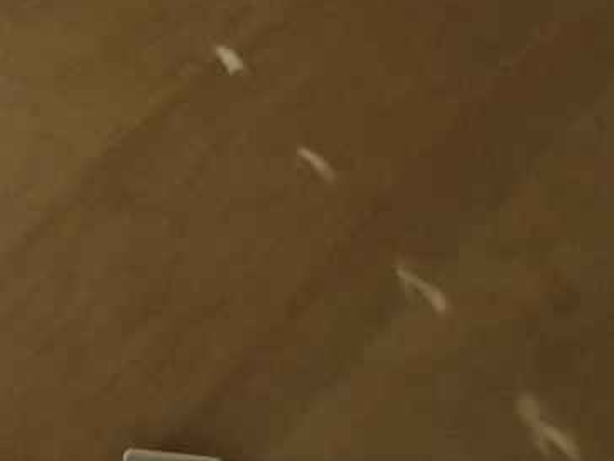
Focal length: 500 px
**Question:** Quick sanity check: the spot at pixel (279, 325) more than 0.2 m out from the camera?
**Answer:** no

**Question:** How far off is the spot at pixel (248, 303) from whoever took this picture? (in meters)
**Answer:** 0.105 m

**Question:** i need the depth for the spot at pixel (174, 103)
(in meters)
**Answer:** 0.116 m

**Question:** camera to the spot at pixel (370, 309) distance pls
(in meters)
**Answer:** 0.111 m

